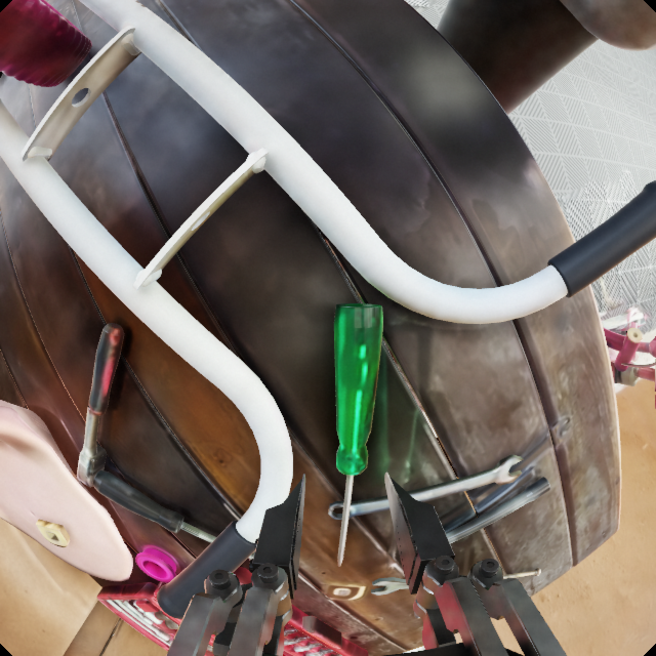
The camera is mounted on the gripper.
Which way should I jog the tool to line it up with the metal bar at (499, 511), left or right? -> Right.
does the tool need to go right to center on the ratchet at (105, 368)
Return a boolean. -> False
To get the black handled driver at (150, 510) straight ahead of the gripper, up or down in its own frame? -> Down.
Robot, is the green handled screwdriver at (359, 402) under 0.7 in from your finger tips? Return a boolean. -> False
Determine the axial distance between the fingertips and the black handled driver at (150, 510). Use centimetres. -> 4.2 cm.
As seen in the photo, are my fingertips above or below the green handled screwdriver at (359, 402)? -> Below.
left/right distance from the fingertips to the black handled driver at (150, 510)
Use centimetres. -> Left by 14.5 cm.
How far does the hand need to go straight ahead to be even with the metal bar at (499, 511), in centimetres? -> 4.5 cm.
